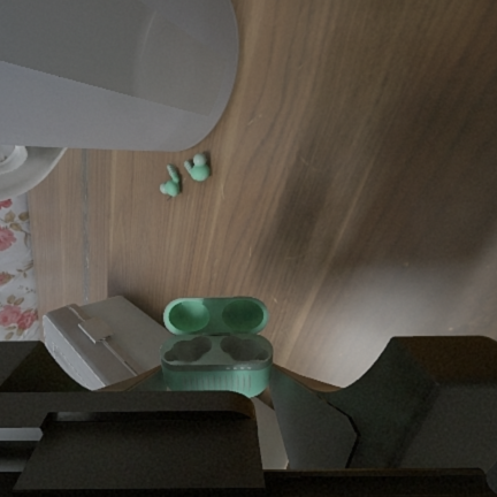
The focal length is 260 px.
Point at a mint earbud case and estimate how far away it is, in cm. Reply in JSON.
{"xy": [218, 354], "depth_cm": 13.1}
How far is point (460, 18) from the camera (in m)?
0.12
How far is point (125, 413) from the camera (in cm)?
3.6
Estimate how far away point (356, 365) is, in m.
0.18
